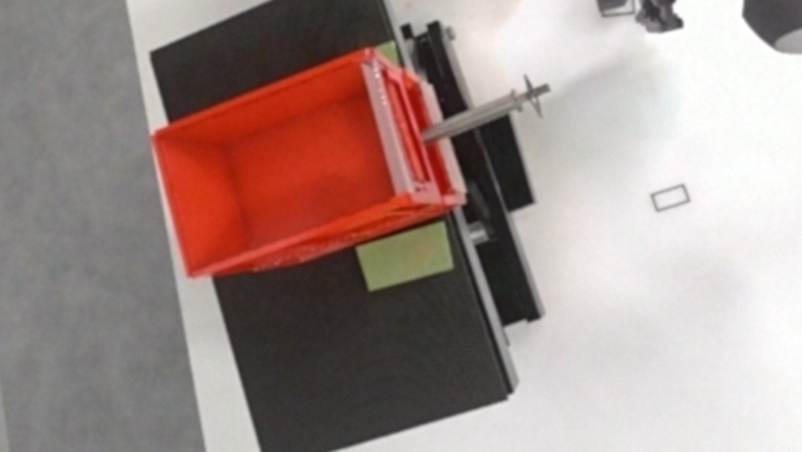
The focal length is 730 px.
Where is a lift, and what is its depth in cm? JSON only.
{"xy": [440, 347], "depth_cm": 60.4}
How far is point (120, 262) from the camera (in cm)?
182.3
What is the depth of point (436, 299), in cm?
60.7
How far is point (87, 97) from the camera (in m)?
1.89
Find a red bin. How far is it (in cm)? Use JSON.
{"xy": [270, 148], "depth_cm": 56.0}
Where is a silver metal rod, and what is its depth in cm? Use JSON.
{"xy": [433, 133], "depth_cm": 55.6}
